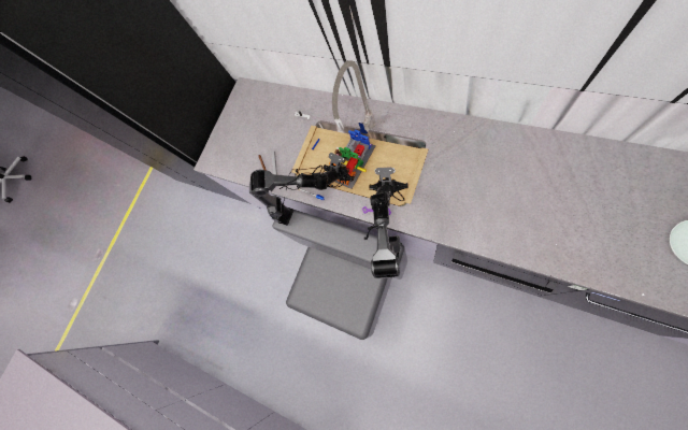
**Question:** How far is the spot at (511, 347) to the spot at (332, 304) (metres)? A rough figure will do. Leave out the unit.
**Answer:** 1.1

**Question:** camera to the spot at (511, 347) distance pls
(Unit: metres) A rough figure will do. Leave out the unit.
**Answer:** 1.9

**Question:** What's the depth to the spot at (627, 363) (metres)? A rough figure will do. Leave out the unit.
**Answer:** 1.7

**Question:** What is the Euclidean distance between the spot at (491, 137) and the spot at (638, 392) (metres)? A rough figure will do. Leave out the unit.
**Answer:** 1.6

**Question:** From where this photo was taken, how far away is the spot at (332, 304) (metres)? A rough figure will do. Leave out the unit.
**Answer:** 1.8

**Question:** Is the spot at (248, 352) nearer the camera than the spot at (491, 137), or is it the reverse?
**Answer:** spot at (491, 137)

